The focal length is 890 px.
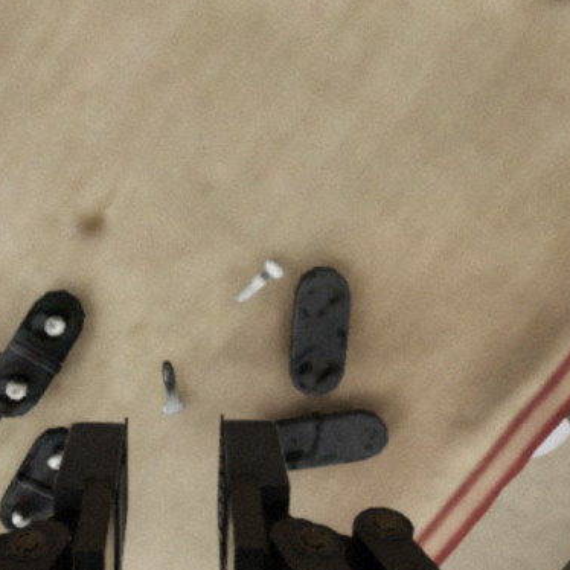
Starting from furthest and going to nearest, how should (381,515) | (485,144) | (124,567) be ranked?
(124,567) > (485,144) > (381,515)

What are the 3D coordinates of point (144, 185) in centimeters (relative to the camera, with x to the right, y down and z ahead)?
(-2.4, -1.7, 14.7)

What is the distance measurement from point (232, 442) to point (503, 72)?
0.239 feet

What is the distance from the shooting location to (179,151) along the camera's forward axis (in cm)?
14.5

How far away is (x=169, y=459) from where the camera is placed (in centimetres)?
16.8

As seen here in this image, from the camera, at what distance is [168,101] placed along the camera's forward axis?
14.1 cm

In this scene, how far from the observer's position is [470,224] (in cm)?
15.6

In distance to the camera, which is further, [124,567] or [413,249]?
[124,567]

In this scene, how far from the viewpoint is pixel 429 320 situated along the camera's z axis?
6.38 inches

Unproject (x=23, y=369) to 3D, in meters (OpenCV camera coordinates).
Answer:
(-0.045, 0.014, 0.151)

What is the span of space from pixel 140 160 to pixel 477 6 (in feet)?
0.196

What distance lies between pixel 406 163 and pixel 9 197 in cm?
6.7

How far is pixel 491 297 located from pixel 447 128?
0.105 ft

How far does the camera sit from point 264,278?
6.00 inches

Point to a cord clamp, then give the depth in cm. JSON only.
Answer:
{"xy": [305, 435], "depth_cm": 16.4}

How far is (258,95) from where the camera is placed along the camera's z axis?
5.60 inches

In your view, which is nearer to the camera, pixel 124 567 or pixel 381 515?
pixel 381 515

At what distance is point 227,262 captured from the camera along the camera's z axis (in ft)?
0.504
